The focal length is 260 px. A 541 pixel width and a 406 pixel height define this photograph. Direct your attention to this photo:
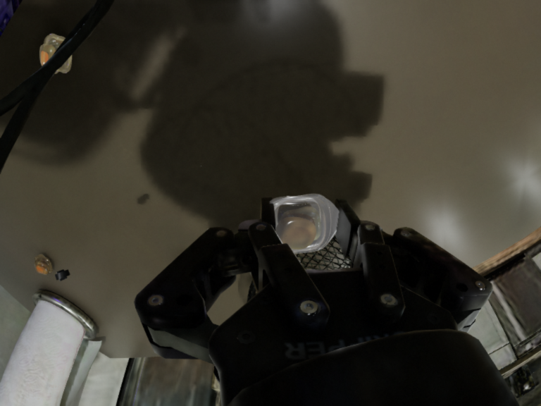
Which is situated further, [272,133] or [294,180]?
[294,180]

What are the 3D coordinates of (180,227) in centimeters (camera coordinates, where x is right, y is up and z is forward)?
(-10.6, -2.9, 29.9)

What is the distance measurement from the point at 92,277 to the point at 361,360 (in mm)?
471

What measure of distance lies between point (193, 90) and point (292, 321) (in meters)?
0.207

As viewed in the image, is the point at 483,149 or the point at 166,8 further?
the point at 483,149

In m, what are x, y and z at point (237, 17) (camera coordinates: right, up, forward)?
(-0.027, 0.149, 0.176)

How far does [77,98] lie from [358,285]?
29.1cm

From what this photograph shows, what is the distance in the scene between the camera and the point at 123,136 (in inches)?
9.18

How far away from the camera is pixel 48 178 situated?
259 mm

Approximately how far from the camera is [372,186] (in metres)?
0.266

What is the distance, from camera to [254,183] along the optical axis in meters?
0.265

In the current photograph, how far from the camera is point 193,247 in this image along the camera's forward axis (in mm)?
105

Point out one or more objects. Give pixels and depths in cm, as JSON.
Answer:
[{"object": "silver paper towel holder", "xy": [44, 294], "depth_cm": 39.6}]

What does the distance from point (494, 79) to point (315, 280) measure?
0.940 feet

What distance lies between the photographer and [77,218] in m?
0.295

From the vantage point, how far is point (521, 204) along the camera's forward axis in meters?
0.277

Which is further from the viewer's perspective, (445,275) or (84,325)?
(84,325)

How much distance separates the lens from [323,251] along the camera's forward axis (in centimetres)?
31.9
